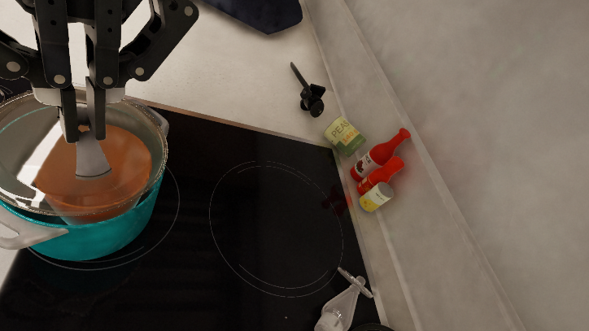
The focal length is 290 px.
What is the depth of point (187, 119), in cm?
38.7
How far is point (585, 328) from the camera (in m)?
0.229
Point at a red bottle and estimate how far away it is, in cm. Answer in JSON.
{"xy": [365, 163], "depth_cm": 42.8}
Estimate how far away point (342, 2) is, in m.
0.669
